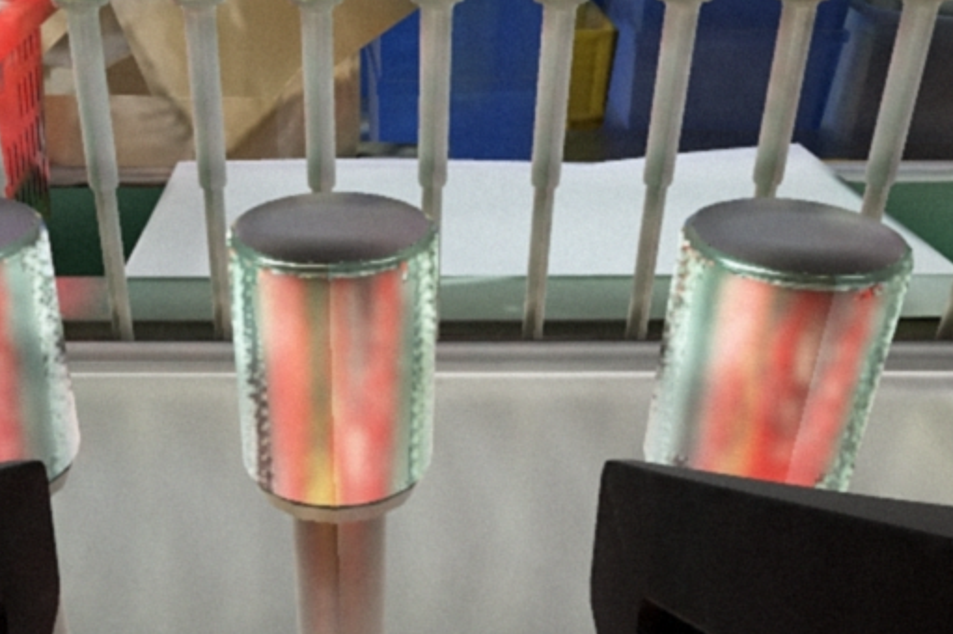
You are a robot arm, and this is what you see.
Q1. Depth to the silver cap at column 303, row 286, please. No need to be exact. Answer in a sentence.
A1. The silver cap at column 303, row 286 has a depth from the camera of 12 cm.

Q2. Depth to the cap at column 776, row 340, please. No need to be exact. Answer in a sentence.
A2. The cap at column 776, row 340 has a depth from the camera of 12 cm.

Q3. Estimate the physical length of the silver cap at column 303, row 286 from the picture. No need to be exact. Answer in a sentence.
A3. At full length, the silver cap at column 303, row 286 measures close to 4 cm.

